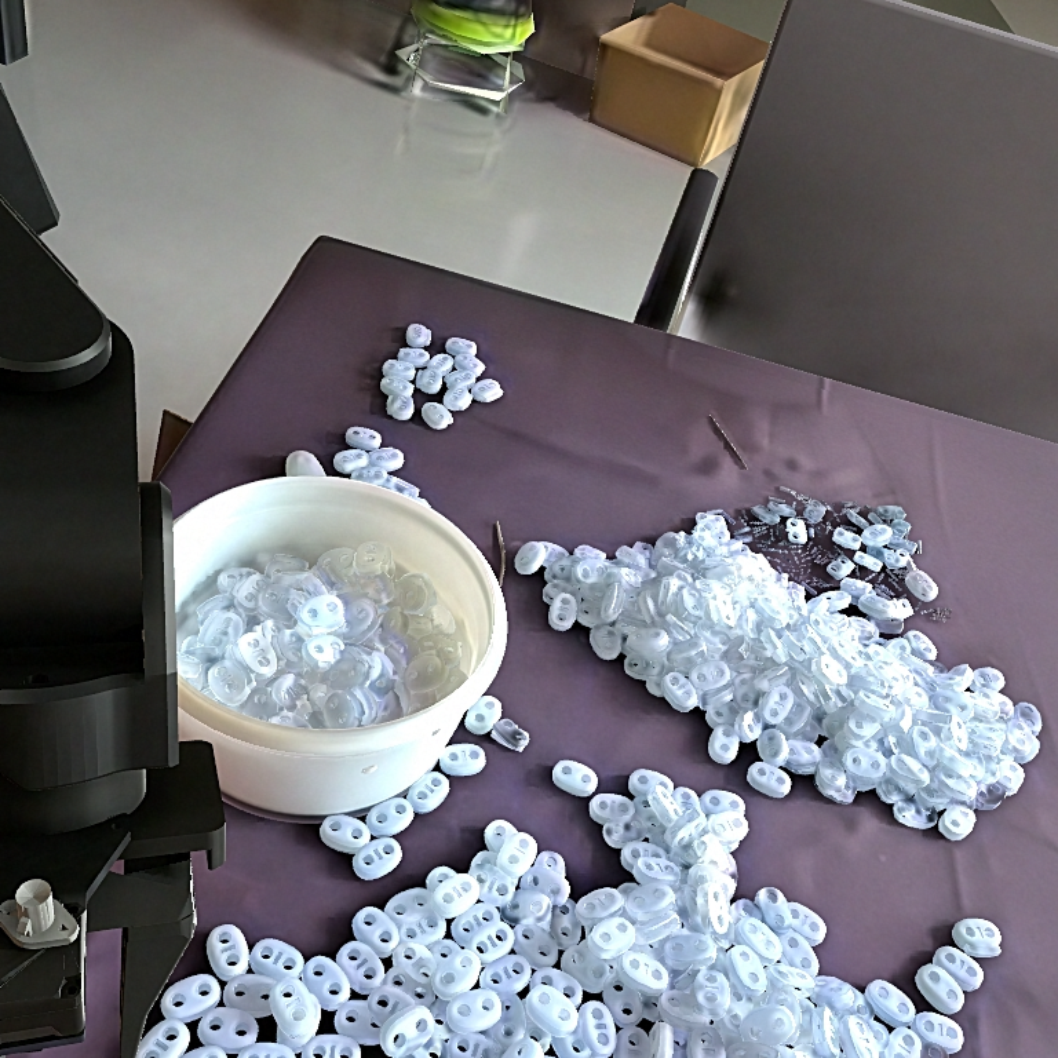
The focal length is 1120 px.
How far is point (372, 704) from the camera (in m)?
0.499
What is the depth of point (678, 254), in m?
1.039
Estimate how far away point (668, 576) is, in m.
0.629
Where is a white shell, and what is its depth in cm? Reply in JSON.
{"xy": [462, 756], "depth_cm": 54.6}
